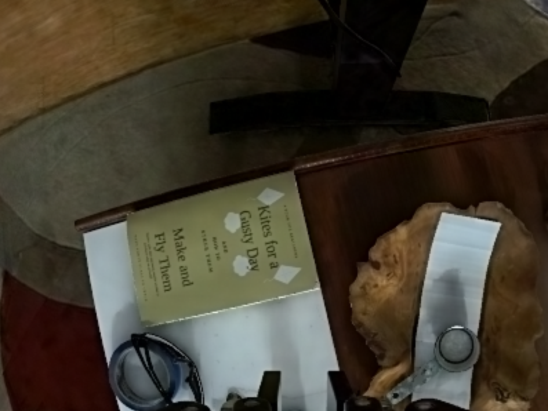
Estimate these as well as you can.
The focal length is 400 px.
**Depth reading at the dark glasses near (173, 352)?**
Its depth is about 42.6 centimeters.

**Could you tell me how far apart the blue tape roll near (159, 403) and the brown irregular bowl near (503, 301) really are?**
Looks like 43.4 centimeters.

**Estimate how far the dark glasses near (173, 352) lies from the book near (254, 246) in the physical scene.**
Around 15.5 centimeters.

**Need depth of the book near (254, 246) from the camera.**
44.2 centimeters or so.

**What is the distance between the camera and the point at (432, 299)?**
About 42.8 centimeters from the camera.

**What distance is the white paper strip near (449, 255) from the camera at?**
About 42.7 centimeters.

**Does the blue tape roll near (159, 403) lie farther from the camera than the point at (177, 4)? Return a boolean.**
false

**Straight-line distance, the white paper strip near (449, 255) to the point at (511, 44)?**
roughly 85.5 centimeters

